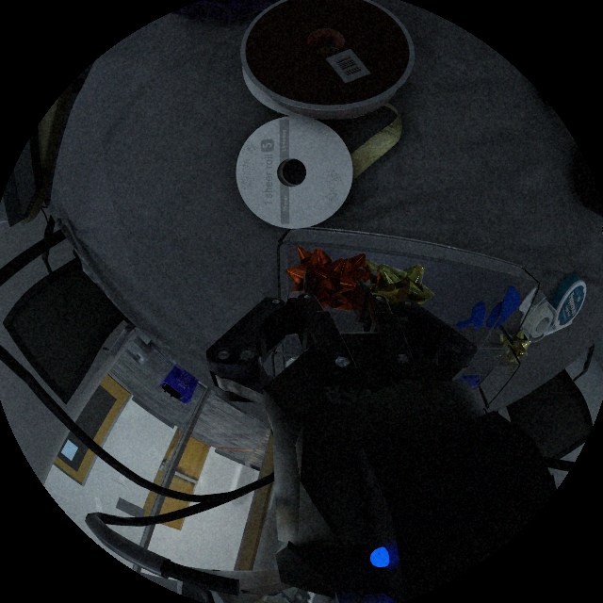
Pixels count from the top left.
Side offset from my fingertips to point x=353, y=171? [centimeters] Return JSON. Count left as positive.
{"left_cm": -1.5}
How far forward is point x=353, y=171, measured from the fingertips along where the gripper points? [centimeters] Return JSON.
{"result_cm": 0.9}
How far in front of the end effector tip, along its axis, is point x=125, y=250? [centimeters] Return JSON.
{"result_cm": 6.8}
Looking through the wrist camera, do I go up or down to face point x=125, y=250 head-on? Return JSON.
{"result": "up"}
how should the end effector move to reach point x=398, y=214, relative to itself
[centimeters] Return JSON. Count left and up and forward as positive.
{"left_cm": -5.3, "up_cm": 5.9, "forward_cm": 0.8}
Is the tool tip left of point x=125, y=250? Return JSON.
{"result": false}
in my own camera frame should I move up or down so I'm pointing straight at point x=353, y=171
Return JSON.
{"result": "up"}
